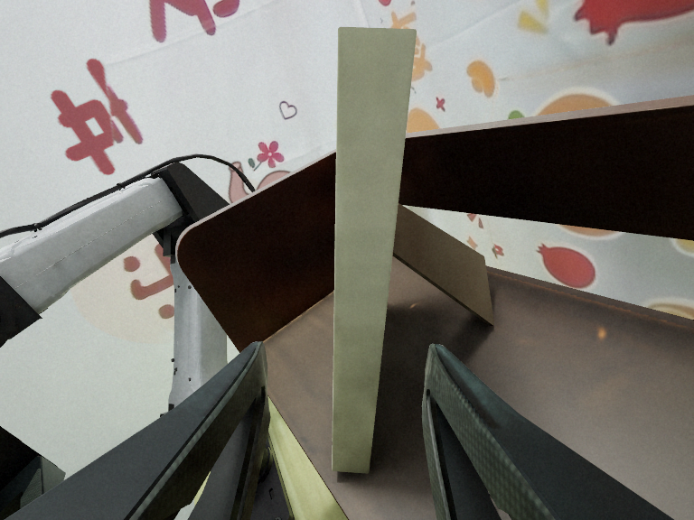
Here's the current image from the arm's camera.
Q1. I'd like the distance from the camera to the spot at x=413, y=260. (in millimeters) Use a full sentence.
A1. From the viewpoint of this photo, the spot at x=413, y=260 is 183 mm away.

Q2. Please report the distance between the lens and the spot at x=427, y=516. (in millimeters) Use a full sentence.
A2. The estimated depth of the spot at x=427, y=516 from the camera is 154 mm.

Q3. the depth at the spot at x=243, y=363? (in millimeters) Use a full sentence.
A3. The spot at x=243, y=363 sits 84 mm from the camera.

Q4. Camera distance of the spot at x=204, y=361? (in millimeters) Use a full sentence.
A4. In this image, the depth of the spot at x=204, y=361 is roughly 412 mm.

